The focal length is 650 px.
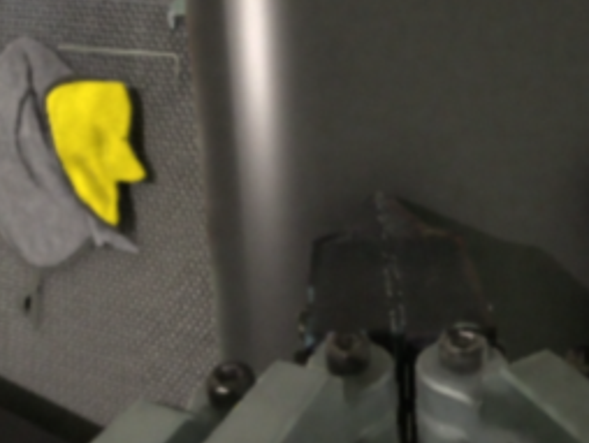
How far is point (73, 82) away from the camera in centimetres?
43.7

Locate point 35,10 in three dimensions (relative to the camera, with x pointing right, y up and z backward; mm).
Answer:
(-176, 144, -467)

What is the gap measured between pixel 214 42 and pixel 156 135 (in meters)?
0.31

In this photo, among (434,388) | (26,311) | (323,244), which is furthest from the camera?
(26,311)

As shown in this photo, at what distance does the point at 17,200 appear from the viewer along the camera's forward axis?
19.11 inches

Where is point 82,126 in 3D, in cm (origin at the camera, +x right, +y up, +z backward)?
(-13.5, 6.0, -43.0)

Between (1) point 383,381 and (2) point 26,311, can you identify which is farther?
(2) point 26,311

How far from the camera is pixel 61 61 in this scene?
457 millimetres

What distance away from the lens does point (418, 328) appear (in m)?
0.08

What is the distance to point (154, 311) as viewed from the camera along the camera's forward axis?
1.501ft

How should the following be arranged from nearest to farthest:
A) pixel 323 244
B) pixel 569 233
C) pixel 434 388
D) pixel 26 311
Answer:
pixel 434 388 → pixel 323 244 → pixel 569 233 → pixel 26 311

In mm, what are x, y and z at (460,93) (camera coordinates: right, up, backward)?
(35, 27, -136)

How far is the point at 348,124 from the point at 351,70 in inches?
0.42

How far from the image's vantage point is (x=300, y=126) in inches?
5.36

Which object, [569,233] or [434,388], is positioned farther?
[569,233]

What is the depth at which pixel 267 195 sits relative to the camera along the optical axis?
13.8cm

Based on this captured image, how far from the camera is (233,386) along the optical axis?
0.07 metres

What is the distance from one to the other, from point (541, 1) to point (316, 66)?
4.9cm

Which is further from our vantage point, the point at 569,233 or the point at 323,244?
the point at 569,233

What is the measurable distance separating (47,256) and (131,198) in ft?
0.28

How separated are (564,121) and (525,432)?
99mm

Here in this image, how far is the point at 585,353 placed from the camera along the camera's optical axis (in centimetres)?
6.5
